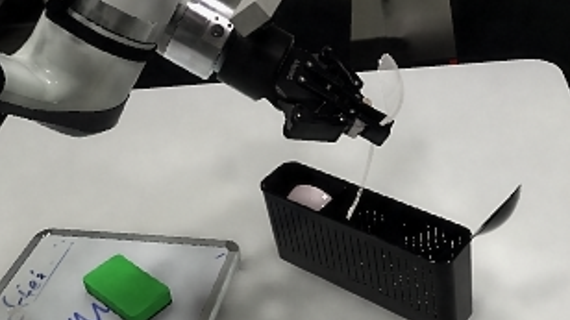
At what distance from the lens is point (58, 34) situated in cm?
70.5

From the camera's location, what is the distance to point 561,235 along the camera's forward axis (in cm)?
101.9

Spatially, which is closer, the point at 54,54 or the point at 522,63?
the point at 54,54

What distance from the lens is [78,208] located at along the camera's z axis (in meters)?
1.200

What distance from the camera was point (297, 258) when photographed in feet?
3.374

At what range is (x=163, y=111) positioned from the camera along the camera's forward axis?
4.531 ft

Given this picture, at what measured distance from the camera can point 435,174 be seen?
1.150m

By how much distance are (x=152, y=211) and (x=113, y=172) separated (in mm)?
124

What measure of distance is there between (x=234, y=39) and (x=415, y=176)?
0.441 meters

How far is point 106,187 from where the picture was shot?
123.1cm

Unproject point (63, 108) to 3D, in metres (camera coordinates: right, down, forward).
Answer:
(-0.184, -0.044, 0.716)

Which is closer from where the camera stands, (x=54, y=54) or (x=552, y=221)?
(x=54, y=54)

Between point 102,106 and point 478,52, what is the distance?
3.416 ft

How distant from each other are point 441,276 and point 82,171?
0.624m

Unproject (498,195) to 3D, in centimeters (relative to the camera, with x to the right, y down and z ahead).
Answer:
(28.0, 4.6, 109.7)

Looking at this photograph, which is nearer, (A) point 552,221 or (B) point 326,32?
(A) point 552,221

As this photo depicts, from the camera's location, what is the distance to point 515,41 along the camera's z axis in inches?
64.08
